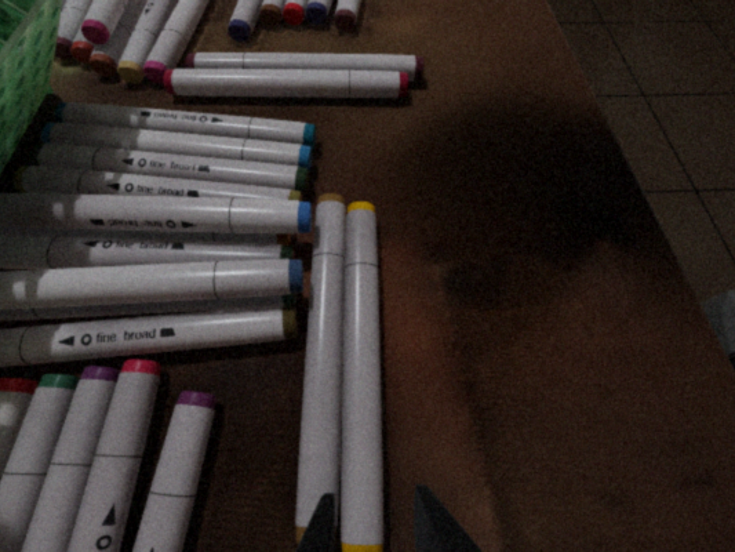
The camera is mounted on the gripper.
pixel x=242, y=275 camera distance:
16 centimetres
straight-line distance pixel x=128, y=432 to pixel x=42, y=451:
3 centimetres
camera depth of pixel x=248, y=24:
26 centimetres
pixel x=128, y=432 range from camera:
14 centimetres
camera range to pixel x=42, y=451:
14 centimetres
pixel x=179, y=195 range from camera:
19 centimetres
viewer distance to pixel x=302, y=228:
18 centimetres
